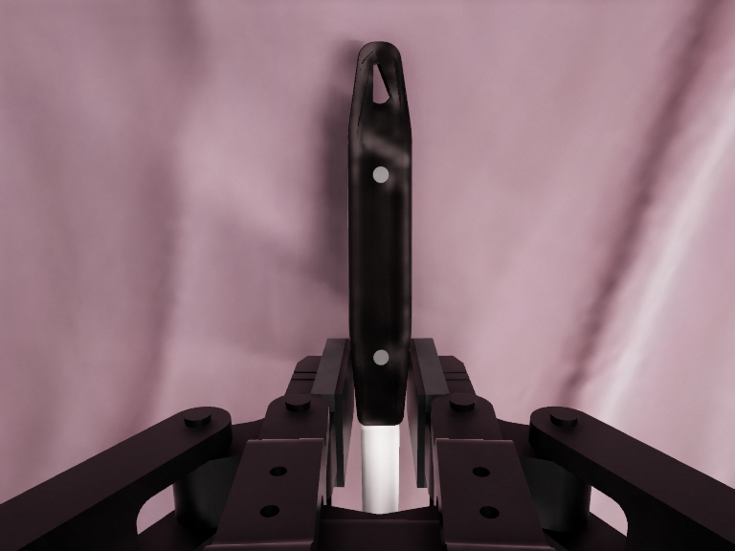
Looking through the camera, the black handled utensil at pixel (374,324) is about 145 millimeters away.
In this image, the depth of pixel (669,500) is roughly 84 millimeters.
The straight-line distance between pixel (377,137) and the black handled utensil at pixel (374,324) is 46 millimeters.
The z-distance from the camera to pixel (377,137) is 143 millimeters.
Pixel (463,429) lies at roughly 105 millimeters from the camera.
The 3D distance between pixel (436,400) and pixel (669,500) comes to 44 millimeters.
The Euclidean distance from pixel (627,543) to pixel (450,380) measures 54 millimeters.
